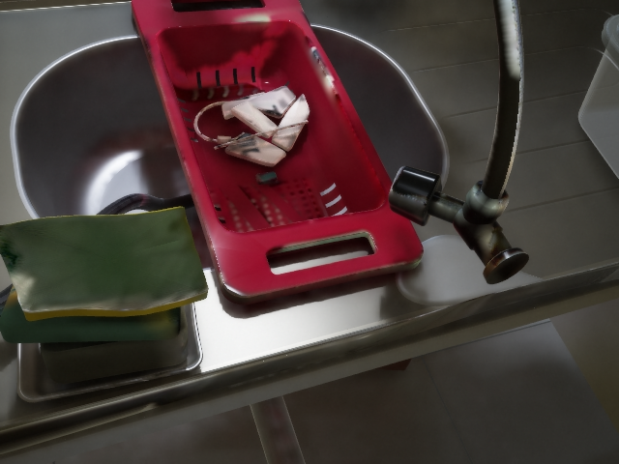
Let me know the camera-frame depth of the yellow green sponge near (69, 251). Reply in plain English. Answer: It's roughly 446 mm from the lens.
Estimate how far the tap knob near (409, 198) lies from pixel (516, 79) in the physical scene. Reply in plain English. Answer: Roughly 131 mm in a straight line.
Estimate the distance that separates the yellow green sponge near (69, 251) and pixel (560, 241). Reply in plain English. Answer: They're about 485 mm apart.
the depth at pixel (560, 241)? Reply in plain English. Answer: The camera is 701 mm from pixel (560, 241).
